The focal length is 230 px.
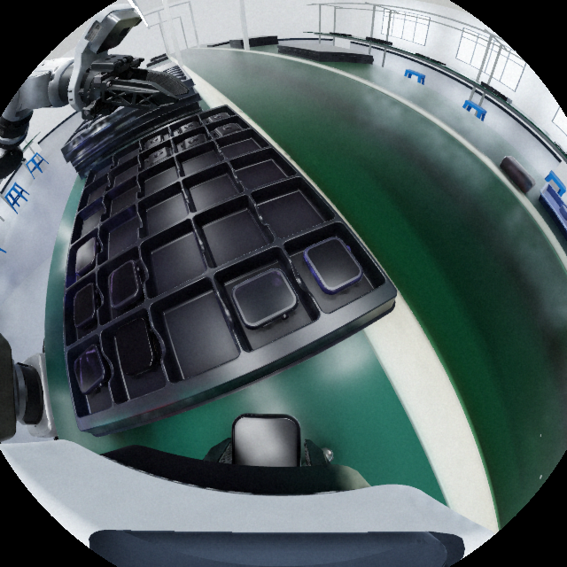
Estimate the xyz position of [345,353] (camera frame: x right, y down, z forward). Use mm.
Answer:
(47, 53, 164)

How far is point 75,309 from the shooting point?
17.1 centimetres

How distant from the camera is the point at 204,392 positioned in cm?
13.6

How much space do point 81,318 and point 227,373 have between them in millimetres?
176

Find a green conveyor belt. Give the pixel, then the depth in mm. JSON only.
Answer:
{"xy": [390, 152], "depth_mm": 279}

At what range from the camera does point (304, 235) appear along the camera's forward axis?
186mm

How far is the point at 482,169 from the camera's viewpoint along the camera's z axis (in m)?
0.28

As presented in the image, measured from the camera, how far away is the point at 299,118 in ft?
1.08

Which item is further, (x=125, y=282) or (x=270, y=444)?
(x=125, y=282)

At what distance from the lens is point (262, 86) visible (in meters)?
0.44

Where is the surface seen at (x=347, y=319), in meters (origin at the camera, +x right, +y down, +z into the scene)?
(0.045, 0.025, 0.152)

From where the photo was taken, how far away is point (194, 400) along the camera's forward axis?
0.14m

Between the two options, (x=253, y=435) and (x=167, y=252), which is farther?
(x=167, y=252)

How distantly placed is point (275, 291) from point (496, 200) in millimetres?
400

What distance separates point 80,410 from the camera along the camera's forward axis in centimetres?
12.7

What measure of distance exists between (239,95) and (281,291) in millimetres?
540

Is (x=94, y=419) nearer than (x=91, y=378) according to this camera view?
Yes

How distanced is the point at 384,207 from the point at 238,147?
0.708 ft
